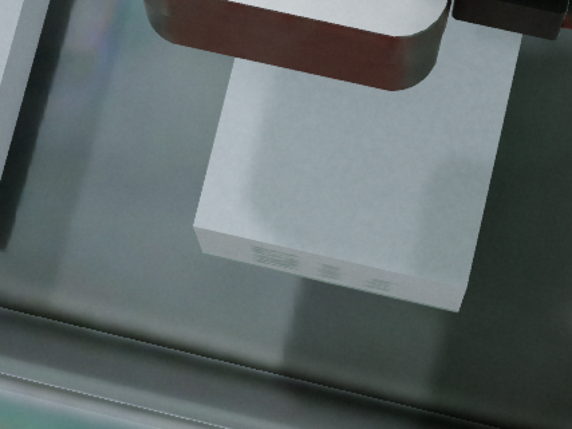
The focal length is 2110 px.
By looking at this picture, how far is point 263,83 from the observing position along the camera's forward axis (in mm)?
352

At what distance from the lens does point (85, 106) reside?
0.448 metres

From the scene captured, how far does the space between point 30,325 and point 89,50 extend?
0.061m

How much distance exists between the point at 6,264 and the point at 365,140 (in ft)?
0.386

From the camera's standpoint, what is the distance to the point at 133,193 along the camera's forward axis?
44.4 centimetres

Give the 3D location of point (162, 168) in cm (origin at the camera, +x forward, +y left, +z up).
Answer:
(44.5, 2.6, 1.0)

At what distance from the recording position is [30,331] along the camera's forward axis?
1.431 feet

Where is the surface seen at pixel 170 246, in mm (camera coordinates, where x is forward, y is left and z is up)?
(441, 24, -7)

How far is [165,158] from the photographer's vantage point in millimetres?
445

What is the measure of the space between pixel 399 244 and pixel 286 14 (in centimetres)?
8.8

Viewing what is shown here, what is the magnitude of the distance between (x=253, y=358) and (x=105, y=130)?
5.8 centimetres

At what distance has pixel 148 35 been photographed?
45.1 centimetres

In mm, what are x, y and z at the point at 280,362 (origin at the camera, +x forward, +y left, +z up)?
(436, 1, -31)

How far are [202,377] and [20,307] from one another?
0.041m

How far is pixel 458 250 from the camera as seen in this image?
34.6 cm

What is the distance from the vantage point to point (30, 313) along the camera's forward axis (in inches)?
17.25

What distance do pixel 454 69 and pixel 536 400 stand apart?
0.105 metres

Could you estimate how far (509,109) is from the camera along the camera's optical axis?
44.7 cm
